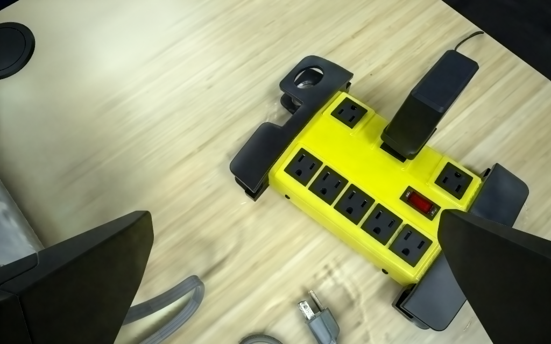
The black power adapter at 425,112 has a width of 3.2cm.
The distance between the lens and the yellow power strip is 33.2cm.
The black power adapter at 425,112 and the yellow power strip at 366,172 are 7.6cm apart.
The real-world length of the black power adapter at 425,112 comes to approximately 9.5cm.
